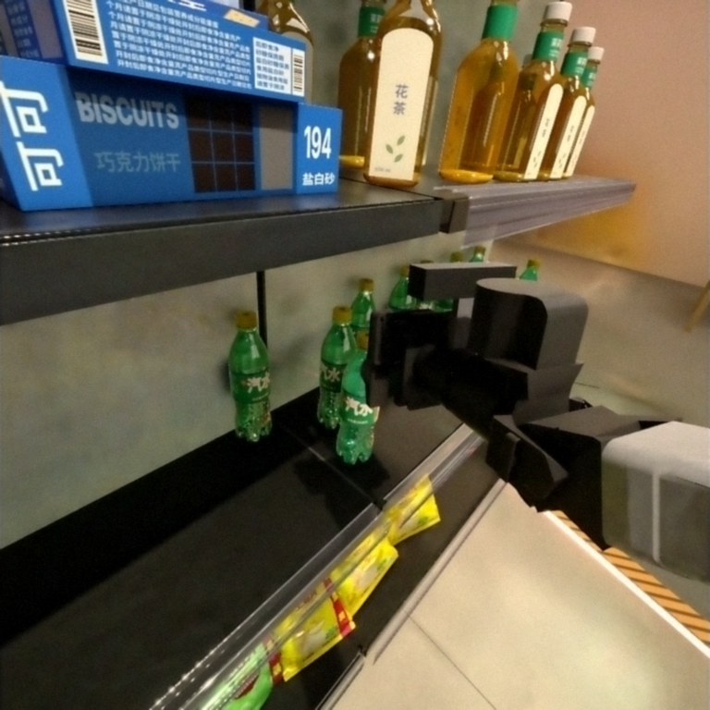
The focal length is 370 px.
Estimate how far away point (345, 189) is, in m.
0.319
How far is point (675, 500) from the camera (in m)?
0.157
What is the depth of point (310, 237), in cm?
22.6
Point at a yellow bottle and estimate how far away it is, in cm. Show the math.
Position in the image: (396, 110)
Edges: (370, 89), (433, 95)
Size in the image = sqrt((433 - 370)**2 + (95 - 89)**2) = 63 px
True size ~ 5.5 cm
Distance from the camera = focal length * true size / size in the image = 370 * 5.5 / 63 = 32.3 cm
